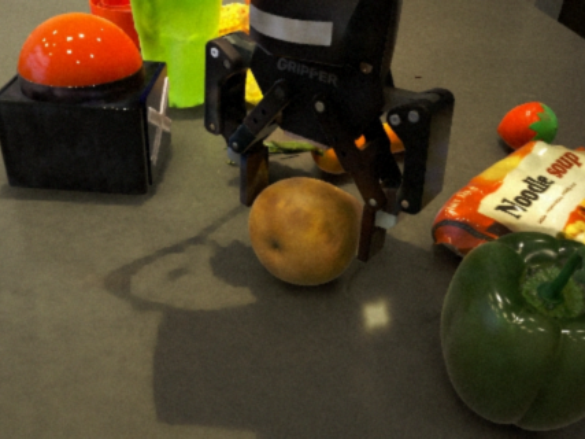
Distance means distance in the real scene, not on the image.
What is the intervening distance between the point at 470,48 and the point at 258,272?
53.0 cm

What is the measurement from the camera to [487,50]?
78.8cm

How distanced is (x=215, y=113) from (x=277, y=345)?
0.14 metres

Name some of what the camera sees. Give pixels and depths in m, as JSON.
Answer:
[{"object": "black box", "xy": [115, 120], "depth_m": 0.426}, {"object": "green bell pepper", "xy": [500, 313], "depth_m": 0.263}, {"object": "red strawberry", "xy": [522, 118], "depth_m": 0.531}, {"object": "brown pear", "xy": [291, 233], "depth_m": 0.349}]

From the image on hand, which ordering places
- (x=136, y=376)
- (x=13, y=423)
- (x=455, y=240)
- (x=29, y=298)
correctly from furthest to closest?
(x=455, y=240) > (x=29, y=298) > (x=136, y=376) > (x=13, y=423)

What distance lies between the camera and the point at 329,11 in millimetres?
269

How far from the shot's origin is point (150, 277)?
0.39m

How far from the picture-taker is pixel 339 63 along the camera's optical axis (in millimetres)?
283

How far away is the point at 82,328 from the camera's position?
34.5cm

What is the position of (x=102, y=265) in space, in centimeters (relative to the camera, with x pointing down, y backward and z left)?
(3.0, -39.2, 12.3)

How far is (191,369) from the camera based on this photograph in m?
0.33

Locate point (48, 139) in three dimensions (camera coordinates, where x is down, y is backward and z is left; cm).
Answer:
(-5.8, -43.6, 17.6)

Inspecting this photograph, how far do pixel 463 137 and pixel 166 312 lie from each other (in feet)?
1.13

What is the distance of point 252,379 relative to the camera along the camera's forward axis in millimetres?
323

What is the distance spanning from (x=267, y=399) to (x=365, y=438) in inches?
2.05

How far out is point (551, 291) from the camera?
0.900ft

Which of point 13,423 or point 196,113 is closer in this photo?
point 13,423

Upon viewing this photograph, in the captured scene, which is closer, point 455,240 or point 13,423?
point 13,423
